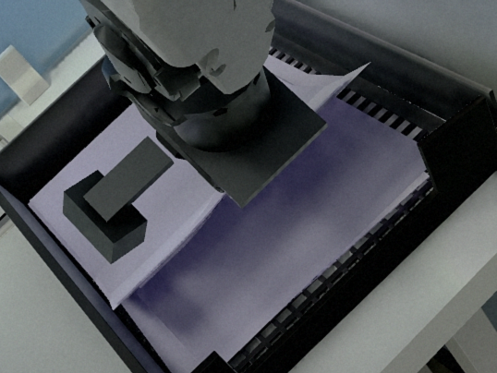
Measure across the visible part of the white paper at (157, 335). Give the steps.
True size: about 1.6 cm
Edges: (149, 343), (167, 327)
Size in pixels = sqrt((167 - 149)^2 + (343 - 327)^2) = 24 px
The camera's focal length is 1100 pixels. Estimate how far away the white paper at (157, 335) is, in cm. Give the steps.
Depth = focal length * true size / size in pixels = 1100 * 1.6 / 24 = 73.3 cm
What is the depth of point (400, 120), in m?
0.775
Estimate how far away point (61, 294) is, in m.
0.865
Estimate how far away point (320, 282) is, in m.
0.722
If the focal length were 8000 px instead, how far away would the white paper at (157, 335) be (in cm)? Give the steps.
Depth = focal length * true size / size in pixels = 8000 * 1.6 / 24 = 533.3 cm
